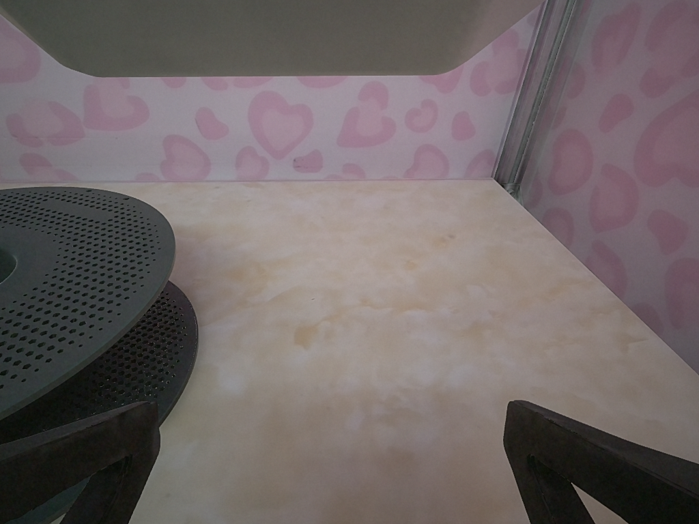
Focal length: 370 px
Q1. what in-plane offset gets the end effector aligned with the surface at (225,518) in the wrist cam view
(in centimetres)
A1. left 4.7 cm and down 7.6 cm

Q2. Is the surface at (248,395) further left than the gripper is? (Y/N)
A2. Y

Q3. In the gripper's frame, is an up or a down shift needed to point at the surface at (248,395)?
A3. down

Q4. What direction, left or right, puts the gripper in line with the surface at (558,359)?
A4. right

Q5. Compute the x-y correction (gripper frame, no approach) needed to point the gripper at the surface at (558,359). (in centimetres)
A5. right 13.6 cm and down 4.8 cm

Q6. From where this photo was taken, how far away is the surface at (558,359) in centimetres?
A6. about 23.4 cm

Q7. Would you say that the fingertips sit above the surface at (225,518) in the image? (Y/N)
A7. Y

